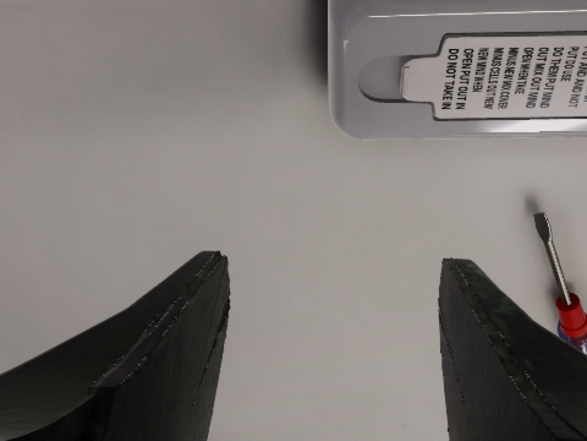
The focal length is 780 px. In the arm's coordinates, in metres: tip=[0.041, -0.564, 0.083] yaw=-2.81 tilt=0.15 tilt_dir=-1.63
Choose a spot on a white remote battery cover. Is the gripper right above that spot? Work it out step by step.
White remote battery cover: at (440, 77)
Going straight down, the gripper lands at: (329, 45)
Error right in the image ≈ 0.027 m
Error up in the image ≈ -0.005 m
Image right, in the arm's axes = (cos(yaw), sin(yaw)) = (cos(-2.81), sin(-2.81)) = (-0.946, -0.326)
Image up, in the arm's axes = (-sin(yaw), cos(yaw)) = (0.326, -0.946)
Move = error right × image right + error up × image up = 0.027 × (-0.946, -0.326) + (-0.005) × (0.326, -0.946) = (-0.027, -0.004) m
Goal = tip + move = (0.041, -0.564) + (-0.027, -0.004) = (0.014, -0.568) m
Distance to move = √((-0.027)² + (-0.004)²) = 0.027 m
Lined up (within 0.02 m)? 0.027 ≥ 0.02, so no
